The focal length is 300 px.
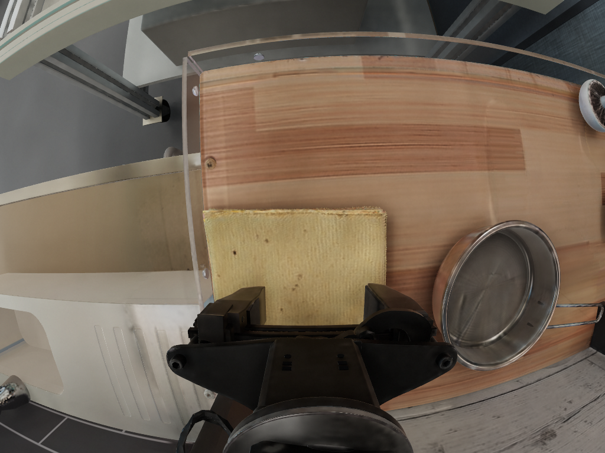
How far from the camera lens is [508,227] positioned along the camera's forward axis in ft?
0.473

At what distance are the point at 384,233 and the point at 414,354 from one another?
0.086 m

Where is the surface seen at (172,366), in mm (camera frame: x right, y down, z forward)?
(-43, 46, 85)

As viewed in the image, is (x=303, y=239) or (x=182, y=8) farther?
(x=182, y=8)

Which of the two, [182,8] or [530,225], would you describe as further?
[182,8]

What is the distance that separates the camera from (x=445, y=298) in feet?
0.483

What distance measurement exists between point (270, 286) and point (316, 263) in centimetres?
3.0

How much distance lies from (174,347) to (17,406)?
26.6 cm

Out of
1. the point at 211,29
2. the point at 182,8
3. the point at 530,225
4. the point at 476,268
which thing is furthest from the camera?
the point at 211,29

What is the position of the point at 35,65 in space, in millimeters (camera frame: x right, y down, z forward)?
(-361, -219, 247)

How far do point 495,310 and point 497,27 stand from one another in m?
0.379

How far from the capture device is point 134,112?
53.2cm

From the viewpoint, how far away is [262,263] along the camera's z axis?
0.558ft

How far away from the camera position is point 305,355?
7.7cm

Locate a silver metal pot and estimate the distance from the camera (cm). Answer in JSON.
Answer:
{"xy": [508, 261], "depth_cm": 17.4}

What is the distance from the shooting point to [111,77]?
1.311 feet

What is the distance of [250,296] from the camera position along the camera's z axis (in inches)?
5.24

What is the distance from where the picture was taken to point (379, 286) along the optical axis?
5.63 inches
